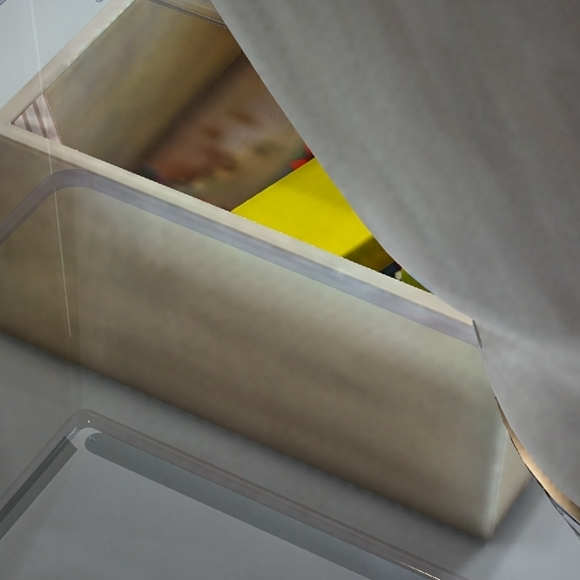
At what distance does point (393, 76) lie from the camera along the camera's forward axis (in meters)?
0.216

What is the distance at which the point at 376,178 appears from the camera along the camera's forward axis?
234 millimetres

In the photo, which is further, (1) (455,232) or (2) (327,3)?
(1) (455,232)

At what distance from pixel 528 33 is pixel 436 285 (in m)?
0.047

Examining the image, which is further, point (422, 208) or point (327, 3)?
point (422, 208)

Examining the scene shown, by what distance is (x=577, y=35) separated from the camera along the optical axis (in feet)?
0.673

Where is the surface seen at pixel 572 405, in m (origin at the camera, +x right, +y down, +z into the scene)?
(0.029, 0.012, 0.266)

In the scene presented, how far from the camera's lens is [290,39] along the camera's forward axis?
0.728 ft

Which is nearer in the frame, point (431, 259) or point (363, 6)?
point (363, 6)

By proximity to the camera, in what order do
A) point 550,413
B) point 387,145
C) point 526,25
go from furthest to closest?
point 550,413, point 387,145, point 526,25

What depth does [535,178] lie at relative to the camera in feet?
0.721

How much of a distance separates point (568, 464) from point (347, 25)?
0.260ft

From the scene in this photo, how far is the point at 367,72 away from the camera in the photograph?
0.218m

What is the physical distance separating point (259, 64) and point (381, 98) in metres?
0.020

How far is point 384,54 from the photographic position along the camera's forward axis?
0.702 feet

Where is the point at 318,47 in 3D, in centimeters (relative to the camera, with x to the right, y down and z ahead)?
(0.2, -2.0, 21.9)

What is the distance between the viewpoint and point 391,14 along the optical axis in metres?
0.209

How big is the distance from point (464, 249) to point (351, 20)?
3.1cm

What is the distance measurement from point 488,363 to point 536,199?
0.219 feet

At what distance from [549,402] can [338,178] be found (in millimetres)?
40

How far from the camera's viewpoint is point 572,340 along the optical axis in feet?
0.790

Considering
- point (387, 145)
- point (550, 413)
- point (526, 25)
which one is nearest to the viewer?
point (526, 25)

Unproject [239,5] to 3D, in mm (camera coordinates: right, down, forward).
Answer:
(-4, -25, 225)
